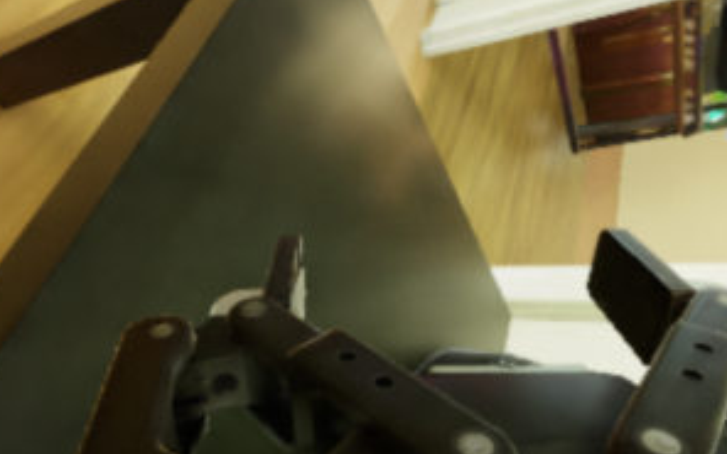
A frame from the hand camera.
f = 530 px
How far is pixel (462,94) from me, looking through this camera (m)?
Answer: 1.890 m
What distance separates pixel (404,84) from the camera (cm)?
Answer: 45.8 cm
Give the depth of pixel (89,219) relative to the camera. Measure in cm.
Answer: 20.5 cm
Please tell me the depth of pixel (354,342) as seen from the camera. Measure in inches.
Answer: 3.7 in
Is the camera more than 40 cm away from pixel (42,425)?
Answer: no
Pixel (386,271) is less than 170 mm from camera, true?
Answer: no
